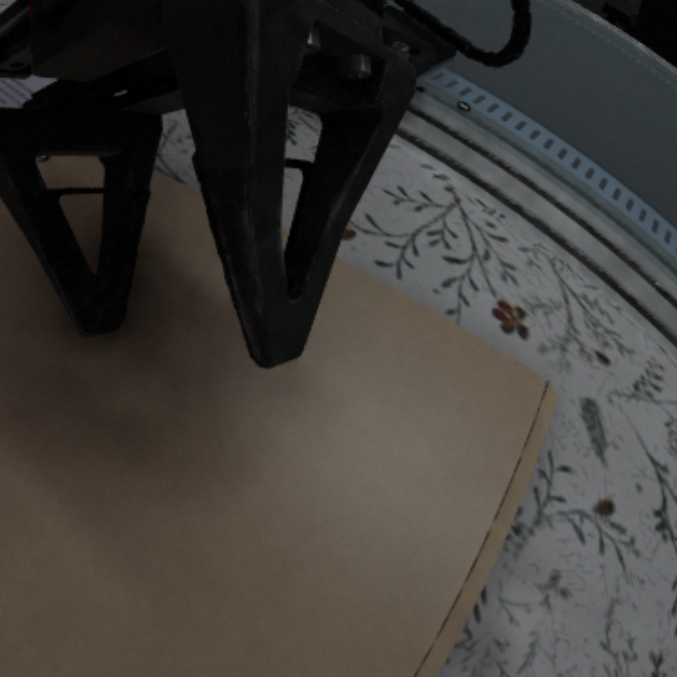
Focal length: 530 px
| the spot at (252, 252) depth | 99 mm |
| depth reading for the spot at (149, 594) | 119 mm |
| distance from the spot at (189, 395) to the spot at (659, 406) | 206 mm |
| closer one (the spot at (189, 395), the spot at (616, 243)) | The spot at (189, 395) |
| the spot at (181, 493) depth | 137 mm |
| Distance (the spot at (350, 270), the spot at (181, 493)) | 101 mm |
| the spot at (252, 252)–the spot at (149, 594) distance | 92 mm |
